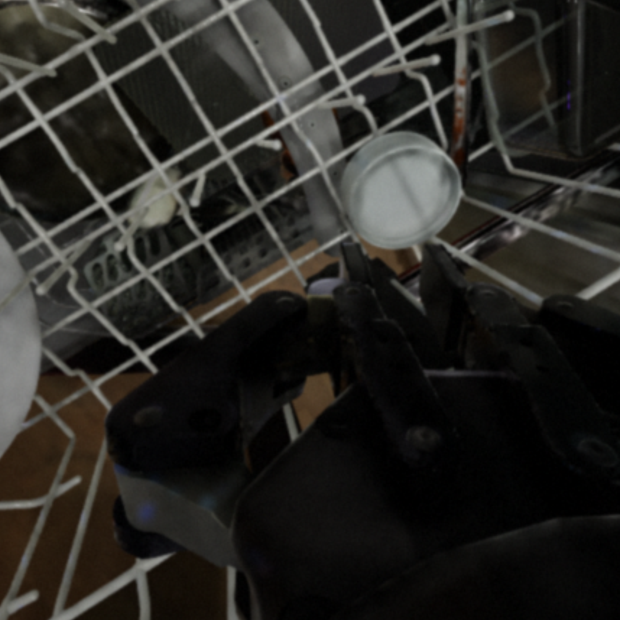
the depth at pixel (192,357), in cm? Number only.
9.9
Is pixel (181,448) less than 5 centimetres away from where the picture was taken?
no
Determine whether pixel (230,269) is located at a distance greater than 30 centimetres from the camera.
yes
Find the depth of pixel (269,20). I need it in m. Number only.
0.273
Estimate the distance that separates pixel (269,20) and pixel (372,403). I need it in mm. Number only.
280
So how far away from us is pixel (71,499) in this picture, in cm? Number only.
104.0
